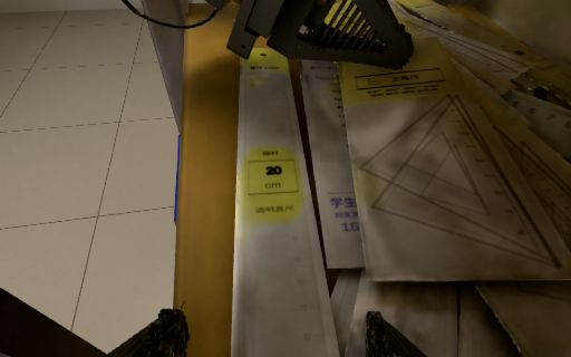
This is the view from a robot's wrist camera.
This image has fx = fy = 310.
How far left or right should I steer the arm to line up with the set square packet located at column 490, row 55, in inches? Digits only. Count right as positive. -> +6
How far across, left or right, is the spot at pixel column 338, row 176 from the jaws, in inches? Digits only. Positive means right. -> +1
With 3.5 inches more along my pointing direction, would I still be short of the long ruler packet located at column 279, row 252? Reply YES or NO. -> NO
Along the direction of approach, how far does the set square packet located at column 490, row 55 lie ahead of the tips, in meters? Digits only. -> 0.17
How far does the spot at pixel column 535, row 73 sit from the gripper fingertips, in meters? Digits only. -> 0.26
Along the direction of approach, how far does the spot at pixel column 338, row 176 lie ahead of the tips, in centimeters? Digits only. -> 8
